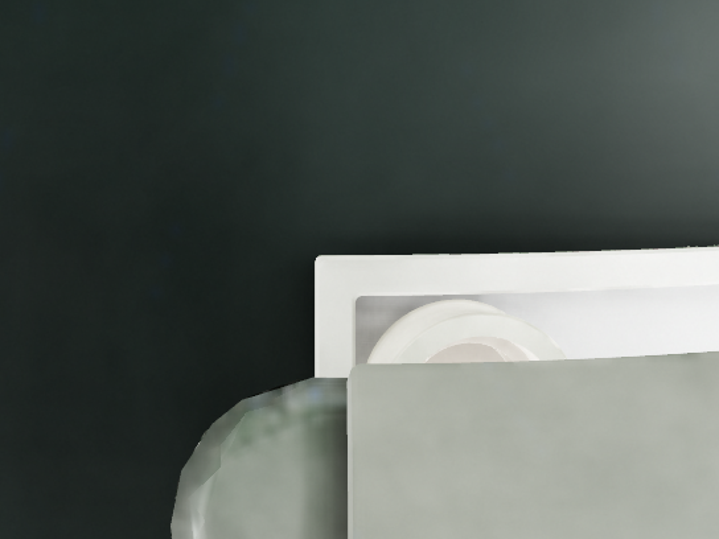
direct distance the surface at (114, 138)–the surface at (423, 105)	6.1 cm
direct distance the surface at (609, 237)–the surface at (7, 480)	13.1 cm
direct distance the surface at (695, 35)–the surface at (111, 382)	13.9 cm
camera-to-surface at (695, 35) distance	17.0 cm
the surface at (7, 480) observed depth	16.5 cm
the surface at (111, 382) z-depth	16.6 cm
